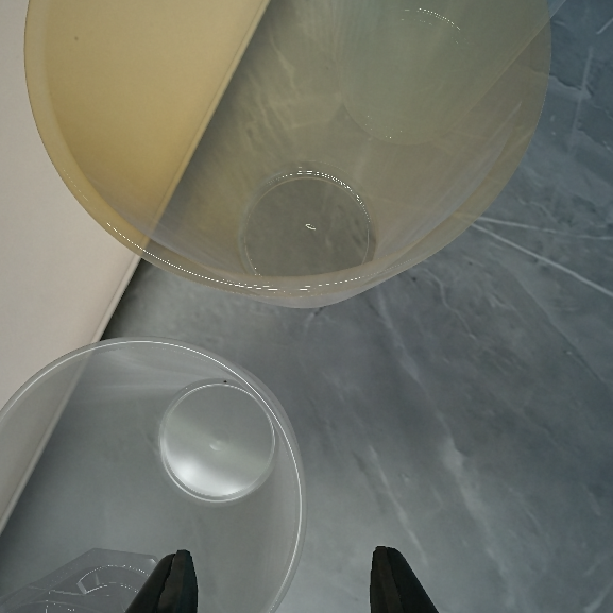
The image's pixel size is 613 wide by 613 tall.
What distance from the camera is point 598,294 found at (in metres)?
0.216

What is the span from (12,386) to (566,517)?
23.5cm

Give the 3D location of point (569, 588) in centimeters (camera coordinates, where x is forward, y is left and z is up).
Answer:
(20.4, -10.6, -11.4)

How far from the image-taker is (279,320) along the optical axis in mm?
218

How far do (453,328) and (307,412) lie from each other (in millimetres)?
71

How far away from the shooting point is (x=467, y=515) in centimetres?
20.8

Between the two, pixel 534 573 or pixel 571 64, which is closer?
pixel 534 573

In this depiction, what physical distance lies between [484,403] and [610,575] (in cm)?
8.4

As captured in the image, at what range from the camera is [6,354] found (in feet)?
0.706

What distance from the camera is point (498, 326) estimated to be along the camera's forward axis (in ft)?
0.707

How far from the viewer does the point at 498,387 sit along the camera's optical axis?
21.3 centimetres

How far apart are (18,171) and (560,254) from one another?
0.778 feet

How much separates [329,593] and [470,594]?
0.057 m

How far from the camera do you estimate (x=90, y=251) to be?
0.718ft

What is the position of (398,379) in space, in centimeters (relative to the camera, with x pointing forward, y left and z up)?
(21.4, -3.9, -3.1)

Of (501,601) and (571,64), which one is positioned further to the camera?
(571,64)

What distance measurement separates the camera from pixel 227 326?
219 millimetres

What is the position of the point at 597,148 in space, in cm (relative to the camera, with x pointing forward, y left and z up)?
(22.2, -12.7, 6.9)

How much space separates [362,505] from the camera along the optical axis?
21.0cm

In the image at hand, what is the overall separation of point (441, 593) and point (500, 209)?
0.530 ft
